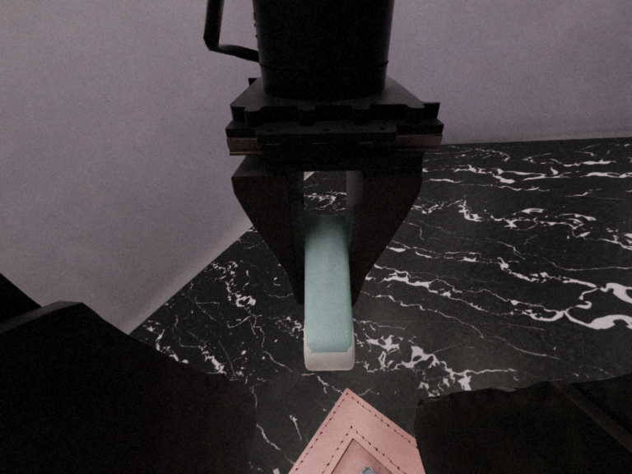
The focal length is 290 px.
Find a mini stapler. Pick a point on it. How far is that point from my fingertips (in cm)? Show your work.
Where the fingertips would meet: at (336, 386), depth ≈ 7.9 cm
Mini stapler: at (327, 306), depth ≈ 12.1 cm
Forward = object depth − fingertip depth = 12.1 − 7.9 = 4.2 cm
Right of the fingertips ≈ -0.1 cm
Down from the fingertips ≈ -1.2 cm
Total distance = √(forward² + right² + down²) = √(4.2² + (-0.1)² + (-1.2)²) = 4.4 cm
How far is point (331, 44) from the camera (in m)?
0.102
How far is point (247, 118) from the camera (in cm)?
10.4
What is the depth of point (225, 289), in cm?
52.7
